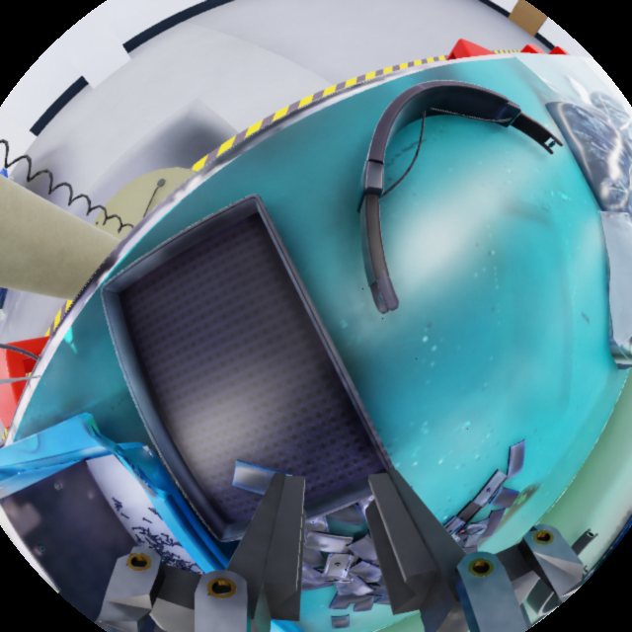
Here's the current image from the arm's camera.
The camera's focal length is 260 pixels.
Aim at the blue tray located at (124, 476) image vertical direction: down
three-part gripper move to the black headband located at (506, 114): 0.15 metres right, then 0.24 metres up, then 0.03 metres forward
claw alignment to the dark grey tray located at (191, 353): 0.07 metres left, then 0.06 metres up
